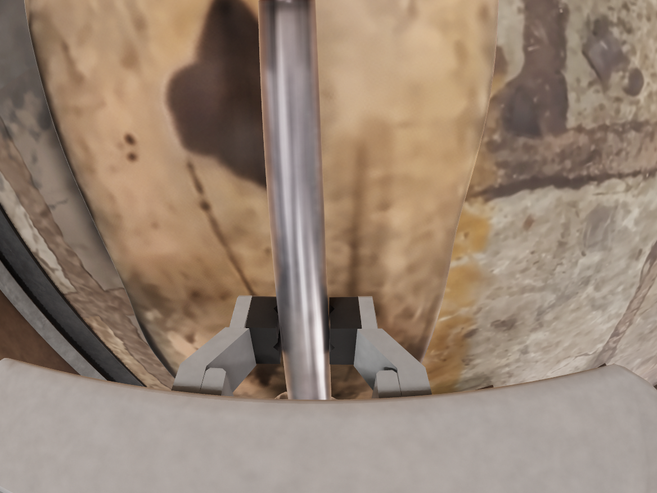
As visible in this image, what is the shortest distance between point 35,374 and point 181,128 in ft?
0.318

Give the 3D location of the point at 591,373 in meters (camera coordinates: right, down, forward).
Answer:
(0.072, 0.035, 0.075)

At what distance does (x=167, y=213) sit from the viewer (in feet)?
0.467

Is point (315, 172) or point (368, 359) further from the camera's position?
point (368, 359)

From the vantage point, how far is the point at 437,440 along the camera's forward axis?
6.5 centimetres

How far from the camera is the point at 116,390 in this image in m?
0.072

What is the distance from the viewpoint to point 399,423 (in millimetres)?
69

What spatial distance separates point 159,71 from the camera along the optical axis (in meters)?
0.104

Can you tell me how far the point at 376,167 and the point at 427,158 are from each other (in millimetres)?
20

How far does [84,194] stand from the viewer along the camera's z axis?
13.5 cm

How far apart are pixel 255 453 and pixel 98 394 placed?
4.2cm

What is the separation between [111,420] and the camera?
6.4cm

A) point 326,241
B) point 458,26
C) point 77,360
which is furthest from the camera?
point 77,360

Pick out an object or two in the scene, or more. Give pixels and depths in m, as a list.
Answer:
- shiny silver rod (295, 281): 0.093 m

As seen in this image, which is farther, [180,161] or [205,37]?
[180,161]

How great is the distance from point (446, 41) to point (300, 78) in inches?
2.67

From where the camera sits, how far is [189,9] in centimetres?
9.2

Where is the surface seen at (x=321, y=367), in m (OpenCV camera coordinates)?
(-0.002, 0.042, 0.120)
